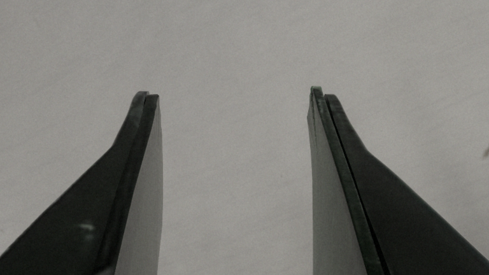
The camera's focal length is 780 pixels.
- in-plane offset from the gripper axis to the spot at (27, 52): left 10.2 cm and down 5.5 cm
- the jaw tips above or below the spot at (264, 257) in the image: above
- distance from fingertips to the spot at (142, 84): 19.7 cm
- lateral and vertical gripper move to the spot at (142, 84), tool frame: left 4.1 cm and down 6.0 cm
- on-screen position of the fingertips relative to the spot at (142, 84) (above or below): below
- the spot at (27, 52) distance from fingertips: 24.1 cm
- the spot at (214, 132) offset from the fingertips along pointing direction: 16.2 cm
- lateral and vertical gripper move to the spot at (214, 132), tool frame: left 0.5 cm and down 7.6 cm
